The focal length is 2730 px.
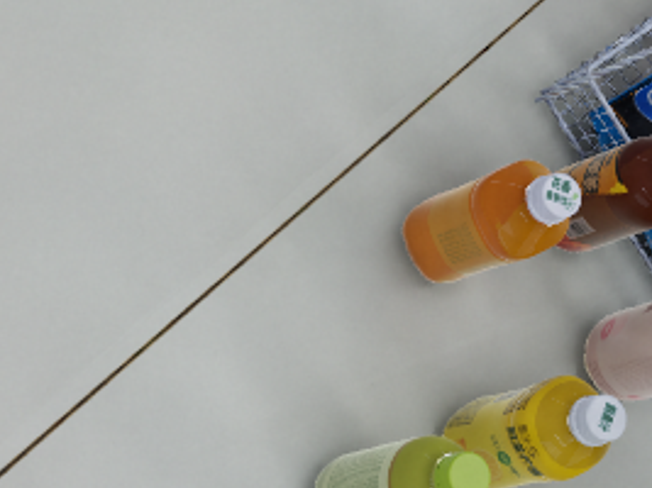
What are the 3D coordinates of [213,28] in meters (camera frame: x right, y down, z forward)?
(-0.073, -0.141, 1.782)

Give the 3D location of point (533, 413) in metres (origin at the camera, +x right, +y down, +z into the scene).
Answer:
(0.128, 0.105, 1.687)

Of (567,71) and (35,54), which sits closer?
(35,54)

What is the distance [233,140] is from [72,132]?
111mm

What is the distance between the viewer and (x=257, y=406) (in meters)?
1.748

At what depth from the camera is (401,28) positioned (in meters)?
1.843

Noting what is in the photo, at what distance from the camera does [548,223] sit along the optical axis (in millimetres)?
1690

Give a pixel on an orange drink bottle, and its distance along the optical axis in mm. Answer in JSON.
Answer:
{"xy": [445, 252], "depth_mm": 1766}

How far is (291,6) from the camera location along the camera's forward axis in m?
1.810

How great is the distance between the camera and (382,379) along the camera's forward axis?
1.790 metres

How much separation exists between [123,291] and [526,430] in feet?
0.877

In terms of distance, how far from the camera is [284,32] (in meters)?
1.804

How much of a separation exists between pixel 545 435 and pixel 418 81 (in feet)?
0.941

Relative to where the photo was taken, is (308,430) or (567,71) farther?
(567,71)

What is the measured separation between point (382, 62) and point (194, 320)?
229 mm

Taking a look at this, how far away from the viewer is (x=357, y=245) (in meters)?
1.800

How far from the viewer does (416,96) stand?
1839 millimetres
